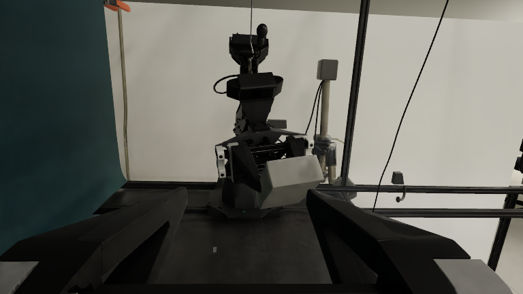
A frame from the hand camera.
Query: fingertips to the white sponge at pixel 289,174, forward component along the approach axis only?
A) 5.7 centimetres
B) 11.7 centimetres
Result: B
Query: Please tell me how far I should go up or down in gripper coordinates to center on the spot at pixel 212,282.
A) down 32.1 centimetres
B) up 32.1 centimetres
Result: A
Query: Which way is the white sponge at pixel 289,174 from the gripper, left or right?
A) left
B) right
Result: B
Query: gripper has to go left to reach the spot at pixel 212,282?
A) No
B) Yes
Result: B
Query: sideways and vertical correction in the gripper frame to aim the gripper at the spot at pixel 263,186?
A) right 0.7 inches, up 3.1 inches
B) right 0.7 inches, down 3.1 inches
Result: B
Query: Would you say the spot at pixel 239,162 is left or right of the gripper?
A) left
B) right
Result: A
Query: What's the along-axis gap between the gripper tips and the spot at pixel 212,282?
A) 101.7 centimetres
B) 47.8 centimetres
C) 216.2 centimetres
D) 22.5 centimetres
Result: D
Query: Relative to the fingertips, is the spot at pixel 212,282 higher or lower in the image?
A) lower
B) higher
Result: A
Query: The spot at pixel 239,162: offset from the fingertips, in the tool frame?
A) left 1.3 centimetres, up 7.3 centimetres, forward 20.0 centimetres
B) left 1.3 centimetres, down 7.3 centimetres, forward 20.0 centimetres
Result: B
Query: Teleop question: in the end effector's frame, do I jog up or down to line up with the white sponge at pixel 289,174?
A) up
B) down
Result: B
